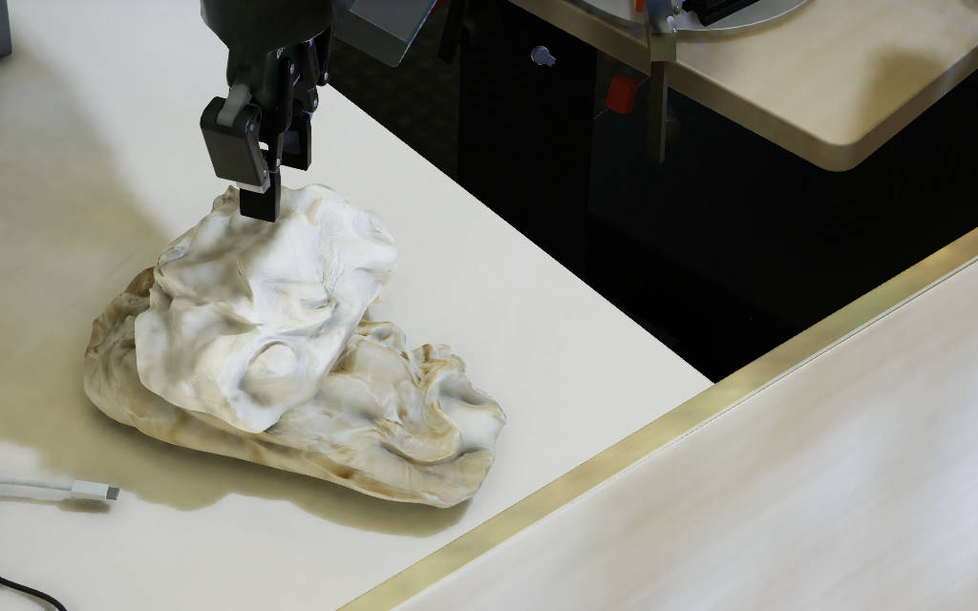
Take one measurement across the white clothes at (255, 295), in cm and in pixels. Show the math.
Actual size ≈ 12.0 cm
Edge pixels: (176, 237), (338, 357)
Apparent size = √((338 - 176)² + (357 - 237)²) = 202 px
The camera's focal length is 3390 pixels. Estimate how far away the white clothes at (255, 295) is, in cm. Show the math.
Distance from the camera = focal length × actual size / apparent size = 3390 × 12.0 / 202 = 201.4 cm
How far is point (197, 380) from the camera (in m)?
1.870
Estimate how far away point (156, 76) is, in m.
2.200
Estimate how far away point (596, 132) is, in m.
3.104
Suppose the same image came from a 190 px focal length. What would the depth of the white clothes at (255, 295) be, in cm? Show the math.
Distance from the camera = focal length × actual size / apparent size = 190 × 12.0 / 202 = 11.3 cm
